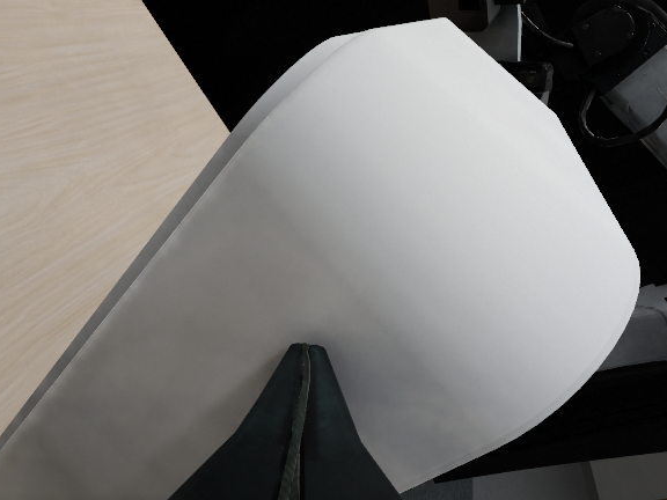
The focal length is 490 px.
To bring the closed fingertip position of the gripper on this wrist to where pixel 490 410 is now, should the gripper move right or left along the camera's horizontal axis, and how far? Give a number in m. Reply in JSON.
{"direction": "right", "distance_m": 0.036}

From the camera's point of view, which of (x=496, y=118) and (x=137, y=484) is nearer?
(x=496, y=118)

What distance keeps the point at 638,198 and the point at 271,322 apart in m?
1.450

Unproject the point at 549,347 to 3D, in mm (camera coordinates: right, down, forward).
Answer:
(39, 18, 89)

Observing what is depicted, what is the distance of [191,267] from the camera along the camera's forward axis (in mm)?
104

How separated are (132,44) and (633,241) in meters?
1.321

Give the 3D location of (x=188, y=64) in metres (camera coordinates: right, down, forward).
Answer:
(-0.402, -0.513, 1.340)

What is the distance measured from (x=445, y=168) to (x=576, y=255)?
30 millimetres

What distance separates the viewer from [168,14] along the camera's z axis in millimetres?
1257

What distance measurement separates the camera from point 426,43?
13.4cm

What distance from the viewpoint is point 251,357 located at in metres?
0.107

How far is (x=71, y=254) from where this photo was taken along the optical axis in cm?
35.1

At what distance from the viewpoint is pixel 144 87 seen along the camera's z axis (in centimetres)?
49.9

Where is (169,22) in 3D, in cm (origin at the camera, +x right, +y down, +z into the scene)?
(-43.1, -59.8, 127.4)

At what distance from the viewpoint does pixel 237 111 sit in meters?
1.374

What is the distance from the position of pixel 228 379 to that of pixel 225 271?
1.10 inches

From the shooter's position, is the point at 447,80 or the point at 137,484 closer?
the point at 447,80

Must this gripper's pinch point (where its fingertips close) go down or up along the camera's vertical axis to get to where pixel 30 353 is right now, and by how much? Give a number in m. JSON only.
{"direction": "down", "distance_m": 0.040}

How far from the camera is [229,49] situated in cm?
127.9

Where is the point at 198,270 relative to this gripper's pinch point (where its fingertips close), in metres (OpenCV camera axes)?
(-0.022, -0.021, 0.003)

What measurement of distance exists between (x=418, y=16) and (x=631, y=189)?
69.8cm

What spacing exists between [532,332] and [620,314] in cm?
1.9

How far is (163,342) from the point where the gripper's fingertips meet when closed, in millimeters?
37

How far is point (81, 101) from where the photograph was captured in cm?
42.0

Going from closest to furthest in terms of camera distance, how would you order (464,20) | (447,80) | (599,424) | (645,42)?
(447,80), (464,20), (645,42), (599,424)

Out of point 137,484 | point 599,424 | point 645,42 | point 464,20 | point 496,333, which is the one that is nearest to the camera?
point 496,333

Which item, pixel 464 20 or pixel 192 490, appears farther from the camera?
pixel 464 20
